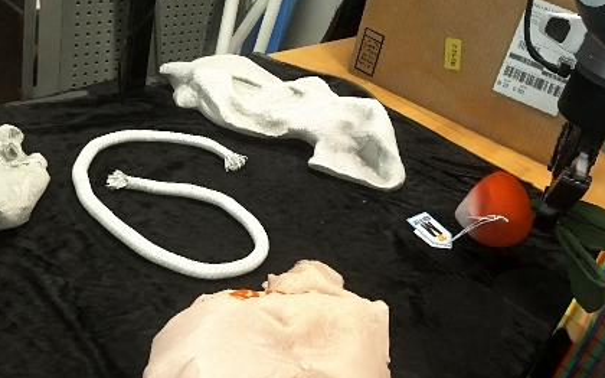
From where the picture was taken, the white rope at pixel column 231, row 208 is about 627 millimetres away.
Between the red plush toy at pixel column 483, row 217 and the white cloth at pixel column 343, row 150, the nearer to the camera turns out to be the red plush toy.
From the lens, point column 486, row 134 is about 942 millimetres away.
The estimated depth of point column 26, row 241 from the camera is 550 millimetres.
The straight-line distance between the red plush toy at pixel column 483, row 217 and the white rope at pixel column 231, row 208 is 253 millimetres.
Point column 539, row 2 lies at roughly 815 millimetres from the camera.
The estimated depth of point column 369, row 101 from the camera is 770 millimetres.
